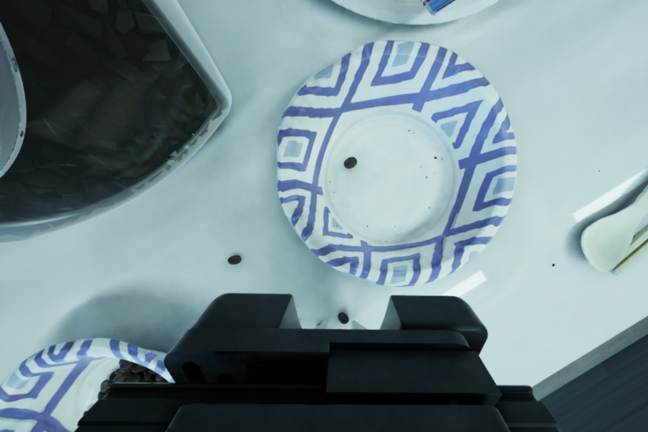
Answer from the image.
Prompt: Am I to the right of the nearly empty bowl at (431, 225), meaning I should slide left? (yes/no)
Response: no

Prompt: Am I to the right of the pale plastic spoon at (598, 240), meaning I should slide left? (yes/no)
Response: no

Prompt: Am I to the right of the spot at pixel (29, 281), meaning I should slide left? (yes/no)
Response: yes

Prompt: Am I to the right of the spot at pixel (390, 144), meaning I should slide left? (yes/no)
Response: no

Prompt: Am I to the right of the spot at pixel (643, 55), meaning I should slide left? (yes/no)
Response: no

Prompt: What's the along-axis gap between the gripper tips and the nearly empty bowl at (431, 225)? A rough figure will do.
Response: About 4 centimetres, forward only.

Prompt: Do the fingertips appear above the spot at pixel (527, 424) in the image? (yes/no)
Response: Yes.

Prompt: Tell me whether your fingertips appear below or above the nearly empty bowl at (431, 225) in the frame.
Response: The fingertips appear below the nearly empty bowl at (431, 225) in the frame.

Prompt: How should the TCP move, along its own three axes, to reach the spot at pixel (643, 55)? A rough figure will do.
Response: Move 24 centimetres to the right, 19 centimetres up and 10 centimetres forward.

